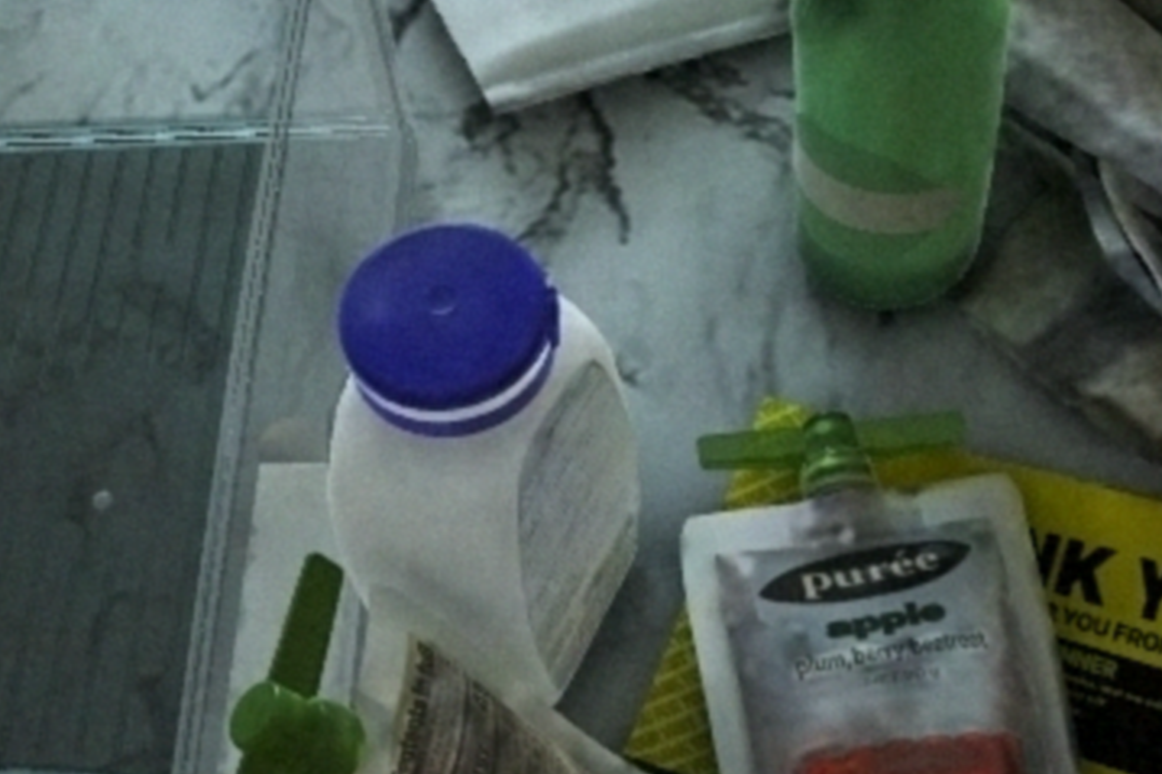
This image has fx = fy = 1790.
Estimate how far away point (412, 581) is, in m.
0.360
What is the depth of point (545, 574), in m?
0.376
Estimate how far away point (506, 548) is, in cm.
35.4
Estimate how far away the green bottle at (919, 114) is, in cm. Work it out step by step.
Actual span: about 4.7 cm
Opposite edges: (793, 114), (1000, 114)
Span in the image = 1000 - 793 = 207 px
Depth = focal length * actual span / span in the image = 1790 * 4.7 / 207 = 40.6 cm
